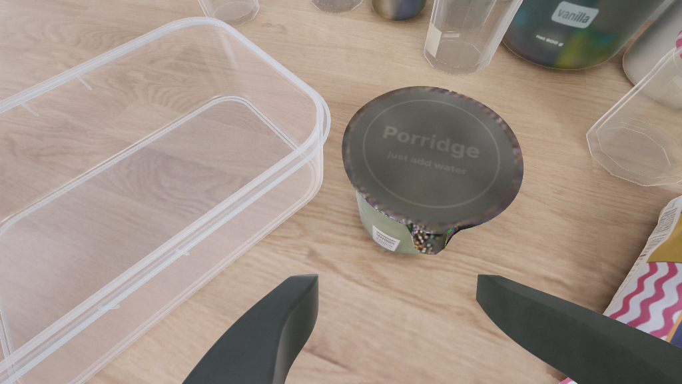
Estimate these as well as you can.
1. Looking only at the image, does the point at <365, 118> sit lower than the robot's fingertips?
no
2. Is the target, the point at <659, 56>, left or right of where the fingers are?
right
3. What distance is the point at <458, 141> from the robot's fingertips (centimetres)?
8.5 centimeters
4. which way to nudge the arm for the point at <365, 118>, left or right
left
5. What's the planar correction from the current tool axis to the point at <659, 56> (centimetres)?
right by 26.0 centimeters, then up by 16.8 centimeters
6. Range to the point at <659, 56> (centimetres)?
24.2 centimeters
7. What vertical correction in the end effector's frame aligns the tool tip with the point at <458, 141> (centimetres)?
up by 7.8 centimeters
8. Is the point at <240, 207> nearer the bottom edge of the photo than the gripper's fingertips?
no
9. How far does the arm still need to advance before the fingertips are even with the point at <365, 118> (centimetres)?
1.6 centimeters
